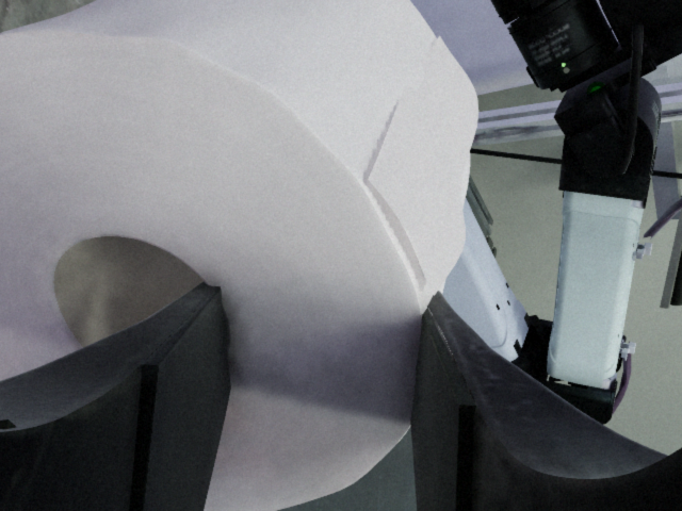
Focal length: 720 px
Question: is pixel (x=239, y=92) behind pixel (x=378, y=377) depth-wise
(yes/no)
Answer: No

Question: Which one is closer up, pixel (x=51, y=230) or pixel (x=616, y=458)?
Answer: Pixel (x=616, y=458)

Question: the depth at pixel (x=454, y=358)?
Answer: 10.1 centimetres

Question: I wonder if pixel (x=646, y=461) is further away from the camera than pixel (x=352, y=261). (yes/no)
Answer: No

Question: Distance, pixel (x=352, y=261) to pixel (x=646, y=461)?
Answer: 6.5 centimetres

Question: How far are pixel (x=239, y=92) and pixel (x=454, y=358) from each other?
Answer: 5.2 centimetres

